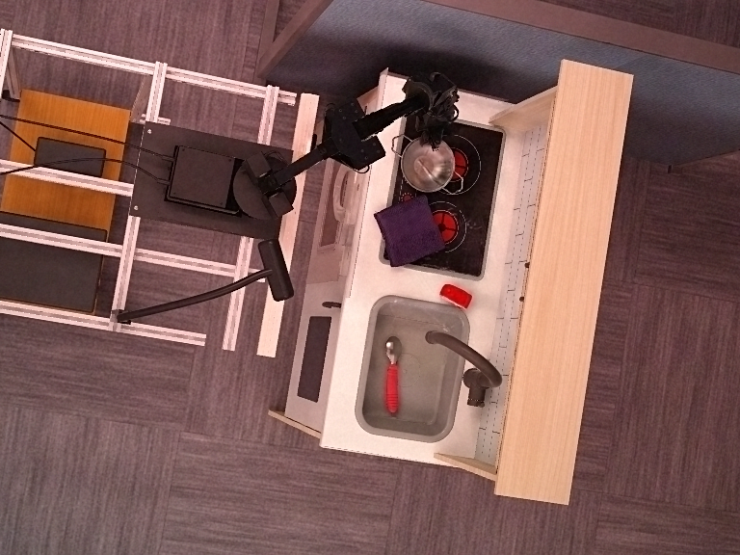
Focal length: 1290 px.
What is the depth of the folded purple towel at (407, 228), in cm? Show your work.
True size ≈ 10.3 cm
Opposite edges: (397, 203), (419, 258)
Apparent size = √((419 − 397)² + (258 − 203)²) = 59 px
Distance from the camera = focal length × true size / apparent size = 1290 × 10.3 / 59 = 225.2 cm
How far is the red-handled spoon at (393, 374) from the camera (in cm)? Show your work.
True size ≈ 13.8 cm
Opposite edges: (393, 336), (393, 413)
Apparent size = 413 − 336 = 77 px
Distance from the camera = focal length × true size / apparent size = 1290 × 13.8 / 77 = 231.2 cm
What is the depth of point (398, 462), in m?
2.922
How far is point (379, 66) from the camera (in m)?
2.559
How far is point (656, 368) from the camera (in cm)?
307.8
